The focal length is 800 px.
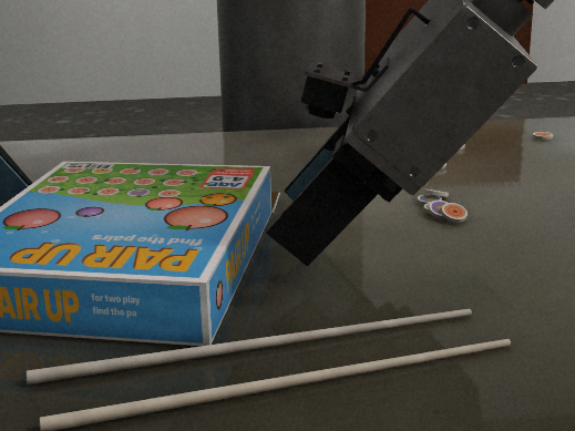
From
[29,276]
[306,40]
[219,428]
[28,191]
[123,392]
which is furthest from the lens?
[306,40]

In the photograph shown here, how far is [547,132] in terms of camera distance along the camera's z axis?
73.5 centimetres

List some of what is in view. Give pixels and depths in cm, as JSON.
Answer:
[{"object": "colourful game box", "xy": [27, 257], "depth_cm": 40.8}, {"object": "chopstick", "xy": [105, 413], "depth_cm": 33.3}]

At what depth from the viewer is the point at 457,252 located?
49.5 cm

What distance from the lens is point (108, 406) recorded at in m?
0.335

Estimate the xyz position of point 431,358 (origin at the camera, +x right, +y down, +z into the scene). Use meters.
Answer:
(0.066, 0.066, 0.376)

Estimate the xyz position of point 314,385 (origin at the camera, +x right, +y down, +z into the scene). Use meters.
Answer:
(0.012, 0.075, 0.360)

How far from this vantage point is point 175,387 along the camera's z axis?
36.0cm

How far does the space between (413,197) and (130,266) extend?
0.851ft

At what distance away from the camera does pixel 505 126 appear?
2.527 feet

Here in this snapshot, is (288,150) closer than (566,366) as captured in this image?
No

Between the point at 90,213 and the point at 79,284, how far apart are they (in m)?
0.088

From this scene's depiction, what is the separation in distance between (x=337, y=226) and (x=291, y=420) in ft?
0.436

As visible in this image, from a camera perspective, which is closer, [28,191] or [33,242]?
[33,242]

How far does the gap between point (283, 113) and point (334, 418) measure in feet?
1.664

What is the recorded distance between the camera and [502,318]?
416 millimetres

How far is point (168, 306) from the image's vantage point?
0.385 m

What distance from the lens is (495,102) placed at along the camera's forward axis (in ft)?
1.210
